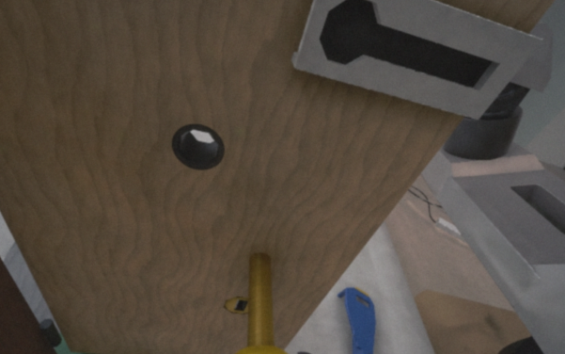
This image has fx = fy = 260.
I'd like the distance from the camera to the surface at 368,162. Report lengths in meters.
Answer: 0.091 m
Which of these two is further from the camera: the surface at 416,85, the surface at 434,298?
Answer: the surface at 434,298
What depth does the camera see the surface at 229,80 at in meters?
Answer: 0.071 m
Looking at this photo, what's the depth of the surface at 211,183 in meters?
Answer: 0.090 m
